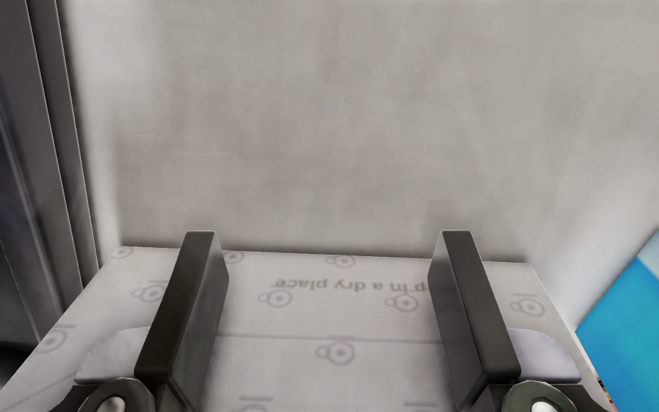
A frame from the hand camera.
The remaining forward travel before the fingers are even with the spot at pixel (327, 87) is 1.0 inches.
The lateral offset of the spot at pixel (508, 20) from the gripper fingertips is 1.7 inches right.
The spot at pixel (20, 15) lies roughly 3.4 inches from the fingertips.
